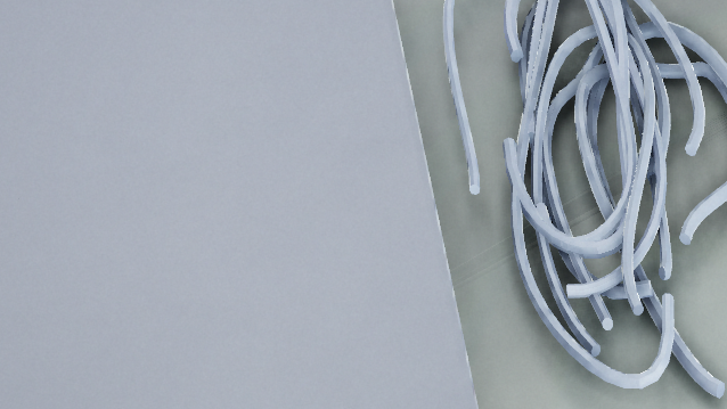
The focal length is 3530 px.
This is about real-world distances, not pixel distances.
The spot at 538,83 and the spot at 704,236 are 0.5 ft apart.
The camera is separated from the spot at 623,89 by 6.7 ft.
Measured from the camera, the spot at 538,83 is 6.8 ft away.
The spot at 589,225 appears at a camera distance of 6.6 ft.
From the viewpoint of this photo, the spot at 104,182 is 6.4 ft away.
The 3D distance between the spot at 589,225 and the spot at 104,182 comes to 0.9 ft.
